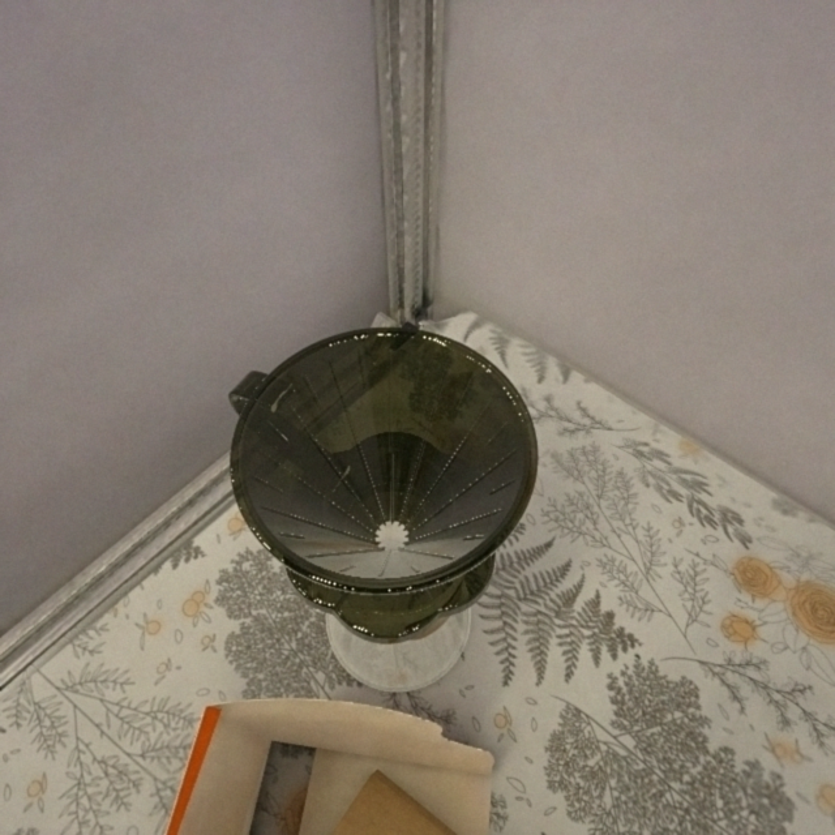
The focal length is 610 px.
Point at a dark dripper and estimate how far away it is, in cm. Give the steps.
Location: (448, 457)
Edges: (328, 336), (453, 614)
Span in the image = √((453 − 328)² + (614 − 336)²) = 305 px
Physical span ≈ 12.3 cm
Distance from the camera = focal length × physical span ÷ span in the image = 610 × 12.3 ÷ 305 = 24.6 cm
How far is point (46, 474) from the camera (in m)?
0.381
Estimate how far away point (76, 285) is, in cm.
32.2
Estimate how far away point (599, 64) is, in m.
0.324
